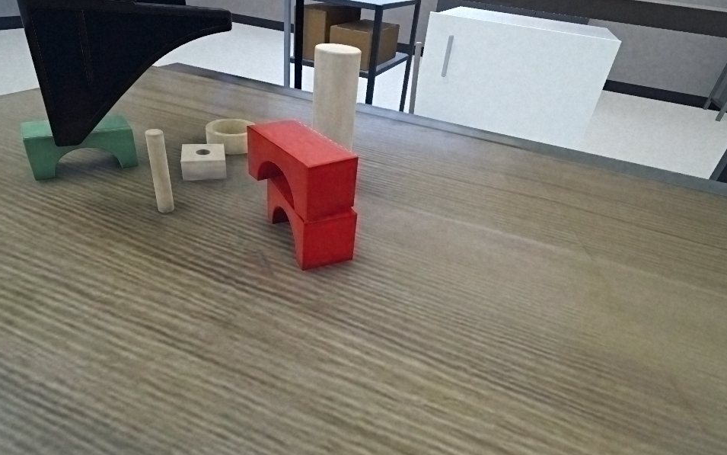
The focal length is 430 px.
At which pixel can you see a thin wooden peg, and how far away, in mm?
(158, 178), 243 mm

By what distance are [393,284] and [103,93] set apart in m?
0.198

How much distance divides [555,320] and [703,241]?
16.8cm

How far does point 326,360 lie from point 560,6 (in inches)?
12.96

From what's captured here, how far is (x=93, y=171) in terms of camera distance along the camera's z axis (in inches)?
11.37

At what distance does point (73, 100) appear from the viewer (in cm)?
23.9

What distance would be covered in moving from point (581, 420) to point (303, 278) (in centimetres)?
13.6

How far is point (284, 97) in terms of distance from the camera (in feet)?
1.570

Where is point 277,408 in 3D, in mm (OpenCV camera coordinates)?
(-31, 66, 156)

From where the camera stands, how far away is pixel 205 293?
0.202 metres

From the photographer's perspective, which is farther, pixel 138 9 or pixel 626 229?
pixel 626 229

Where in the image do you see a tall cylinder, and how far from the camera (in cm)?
(341, 86), 26.5 cm

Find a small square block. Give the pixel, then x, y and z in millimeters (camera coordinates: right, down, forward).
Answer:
(199, 161), at (-110, -44, 288)

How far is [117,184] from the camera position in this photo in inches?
10.97

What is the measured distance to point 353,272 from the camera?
227mm

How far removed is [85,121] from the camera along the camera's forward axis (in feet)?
0.812

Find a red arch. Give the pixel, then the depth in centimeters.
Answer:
(315, 167), 19.6 centimeters

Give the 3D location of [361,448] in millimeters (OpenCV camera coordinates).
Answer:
(-1, 76, 146)

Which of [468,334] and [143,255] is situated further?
[143,255]

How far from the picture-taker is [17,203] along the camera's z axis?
0.814 ft

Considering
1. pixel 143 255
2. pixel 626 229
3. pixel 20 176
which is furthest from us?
pixel 626 229
